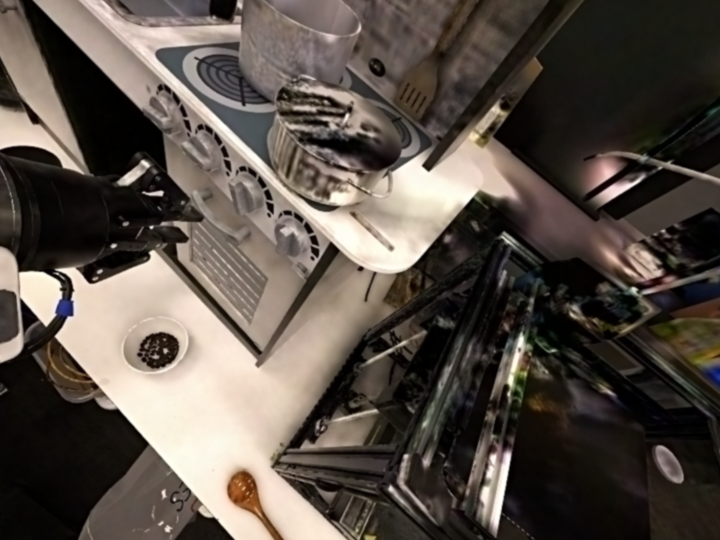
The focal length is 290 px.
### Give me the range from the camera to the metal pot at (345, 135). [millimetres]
245 millimetres.

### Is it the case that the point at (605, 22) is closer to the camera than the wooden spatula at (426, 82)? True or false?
False.

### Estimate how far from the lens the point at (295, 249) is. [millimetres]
308 millimetres.

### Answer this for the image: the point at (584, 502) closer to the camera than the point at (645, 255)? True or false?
True.

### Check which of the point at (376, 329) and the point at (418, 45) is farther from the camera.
The point at (376, 329).

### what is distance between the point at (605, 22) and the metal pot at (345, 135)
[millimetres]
540 millimetres.

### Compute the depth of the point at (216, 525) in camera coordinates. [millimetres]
1118 millimetres.

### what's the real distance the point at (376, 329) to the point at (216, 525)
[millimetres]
1131 millimetres.

